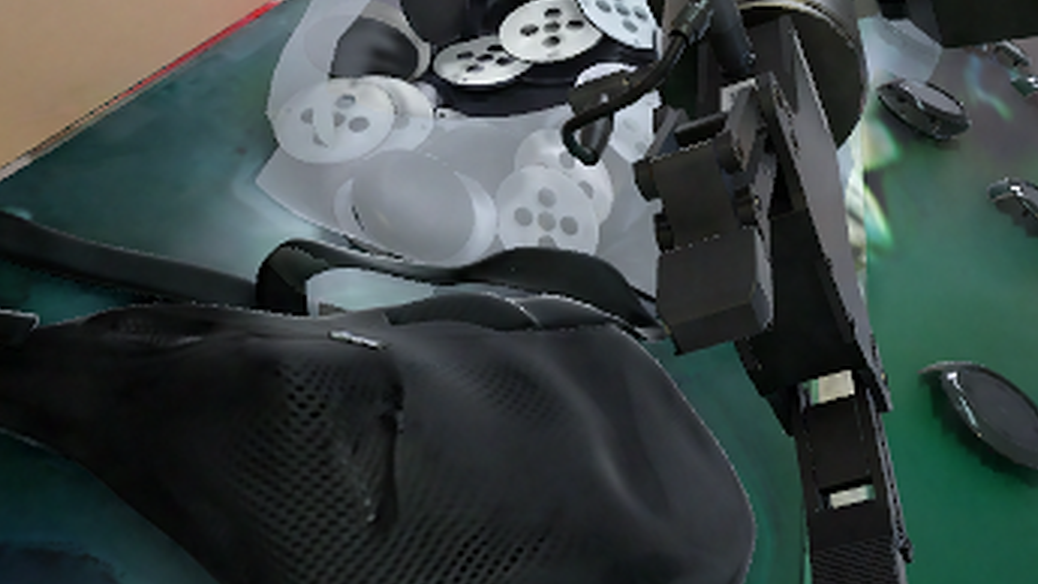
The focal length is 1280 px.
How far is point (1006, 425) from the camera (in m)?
0.778
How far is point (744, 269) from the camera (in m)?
0.207
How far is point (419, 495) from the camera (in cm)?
41.7
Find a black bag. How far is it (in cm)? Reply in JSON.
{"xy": [519, 489], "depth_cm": 44.8}
